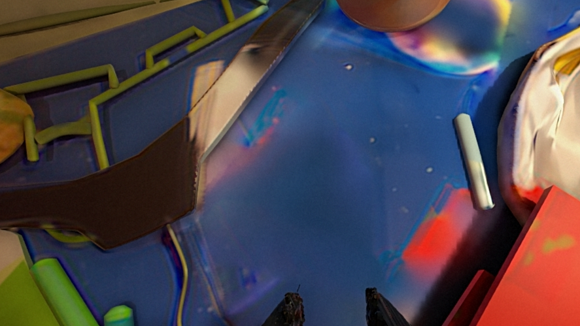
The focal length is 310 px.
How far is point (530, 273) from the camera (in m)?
0.138
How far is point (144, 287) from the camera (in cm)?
19.1
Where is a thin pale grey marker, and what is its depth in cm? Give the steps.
Location: (473, 153)
Opposite edges: (461, 113), (487, 210)
Size in pixels = √((487 − 461)² + (210 − 113)²) = 100 px
Actual size ≈ 6.4 cm
Distance from the camera = focal length × actual size / size in pixels = 310 × 6.4 / 100 = 19.8 cm
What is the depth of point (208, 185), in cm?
20.6
